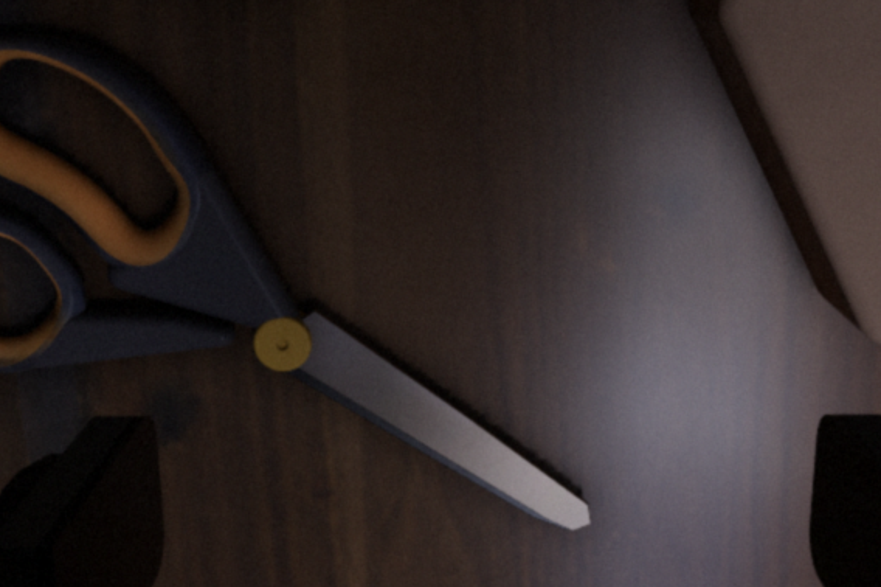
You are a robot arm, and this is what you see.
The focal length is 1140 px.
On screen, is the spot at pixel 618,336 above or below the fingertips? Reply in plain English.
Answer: The spot at pixel 618,336 appears above the fingertips in the shot.
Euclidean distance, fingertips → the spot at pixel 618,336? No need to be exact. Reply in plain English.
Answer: The straight-line distance between the gripper tips and the spot at pixel 618,336 is 16 centimeters.
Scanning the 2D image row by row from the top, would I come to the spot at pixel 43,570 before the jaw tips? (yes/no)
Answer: No.
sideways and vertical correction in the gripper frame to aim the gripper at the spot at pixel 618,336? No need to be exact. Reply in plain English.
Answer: The alignment correction needed for the spot at pixel 618,336 in gripper coordinates is 4 centimeters right and 3 centimeters down.
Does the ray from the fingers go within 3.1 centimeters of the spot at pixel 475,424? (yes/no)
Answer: no
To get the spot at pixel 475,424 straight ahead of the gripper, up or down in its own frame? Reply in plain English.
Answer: In gripper coordinates, pointing straight at the spot at pixel 475,424 requires the gripper to move down.
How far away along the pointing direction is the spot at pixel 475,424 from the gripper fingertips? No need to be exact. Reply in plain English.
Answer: Along the tool axis, the spot at pixel 475,424 sits beyond the tool tip by 14 centimeters.
